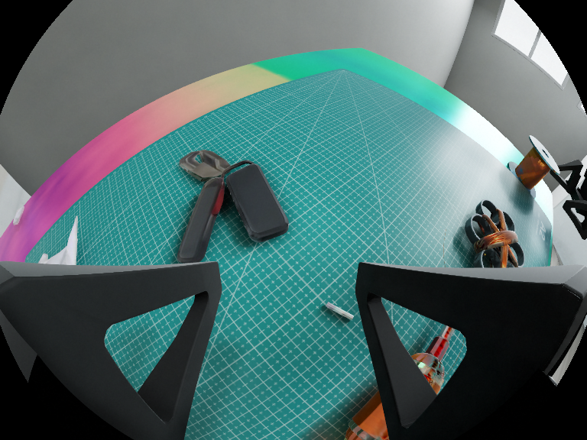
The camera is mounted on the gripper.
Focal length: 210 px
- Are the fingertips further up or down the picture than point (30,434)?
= up
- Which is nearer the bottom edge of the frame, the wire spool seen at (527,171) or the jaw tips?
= the jaw tips
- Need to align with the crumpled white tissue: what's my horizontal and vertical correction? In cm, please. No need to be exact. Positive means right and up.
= (-18, -1)
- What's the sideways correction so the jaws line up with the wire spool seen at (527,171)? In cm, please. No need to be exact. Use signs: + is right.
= +35
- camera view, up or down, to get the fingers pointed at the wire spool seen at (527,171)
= up
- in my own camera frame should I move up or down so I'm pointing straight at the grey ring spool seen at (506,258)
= down
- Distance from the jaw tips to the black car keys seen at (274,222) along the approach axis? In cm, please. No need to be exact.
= 6
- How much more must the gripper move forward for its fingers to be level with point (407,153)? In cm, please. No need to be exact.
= 13
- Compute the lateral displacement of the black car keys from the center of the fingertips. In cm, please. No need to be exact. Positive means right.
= -1
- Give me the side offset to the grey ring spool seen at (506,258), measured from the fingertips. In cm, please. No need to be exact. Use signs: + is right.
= +18
